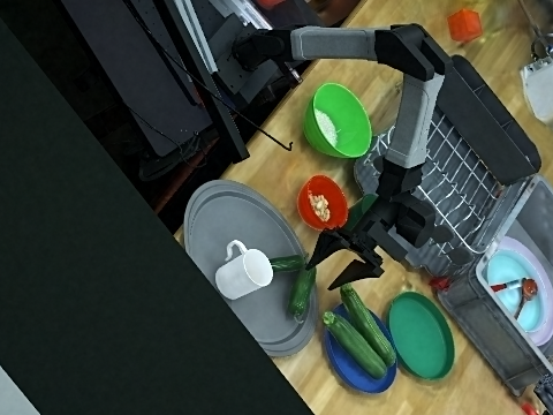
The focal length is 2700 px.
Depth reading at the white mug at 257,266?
4.99 m
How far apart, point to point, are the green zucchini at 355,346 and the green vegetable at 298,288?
0.16 m
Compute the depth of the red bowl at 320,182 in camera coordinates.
5.24 m
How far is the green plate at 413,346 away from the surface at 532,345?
0.25 m
